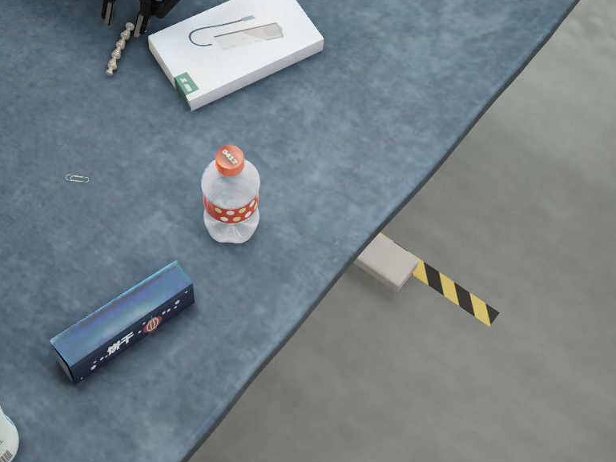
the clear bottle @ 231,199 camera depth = 1.2 m
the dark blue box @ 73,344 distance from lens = 1.2 m
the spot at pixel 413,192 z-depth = 1.3 m
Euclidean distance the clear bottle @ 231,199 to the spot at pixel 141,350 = 0.2 m
